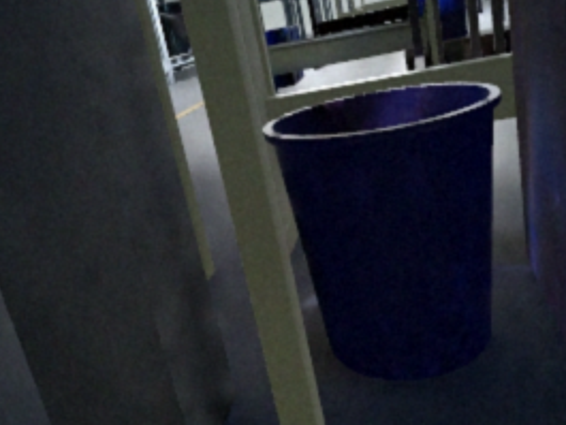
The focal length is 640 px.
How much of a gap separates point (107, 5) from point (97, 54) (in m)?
0.058

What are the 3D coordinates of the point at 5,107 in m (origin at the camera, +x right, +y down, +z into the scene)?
(-0.223, -0.084, 0.520)

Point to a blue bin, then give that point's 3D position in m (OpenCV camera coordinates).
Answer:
(404, 163), at (0.114, -0.045, 0.603)

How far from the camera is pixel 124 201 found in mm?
538

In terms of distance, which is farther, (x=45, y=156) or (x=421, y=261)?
(x=421, y=261)

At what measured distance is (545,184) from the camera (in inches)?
28.14

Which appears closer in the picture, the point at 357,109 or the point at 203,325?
the point at 203,325

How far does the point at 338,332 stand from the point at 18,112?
40.7 centimetres

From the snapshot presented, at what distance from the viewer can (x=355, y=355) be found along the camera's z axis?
0.719 metres

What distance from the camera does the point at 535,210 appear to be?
2.667 feet

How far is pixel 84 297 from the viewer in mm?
566

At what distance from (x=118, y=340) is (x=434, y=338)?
1.070ft

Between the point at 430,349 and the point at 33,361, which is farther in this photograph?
the point at 430,349

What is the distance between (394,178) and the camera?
609mm

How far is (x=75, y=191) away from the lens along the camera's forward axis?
1.748 ft

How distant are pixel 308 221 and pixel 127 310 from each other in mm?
219

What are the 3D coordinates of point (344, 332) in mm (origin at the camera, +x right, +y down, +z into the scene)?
(69, 135, 715)

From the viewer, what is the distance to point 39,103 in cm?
51.4
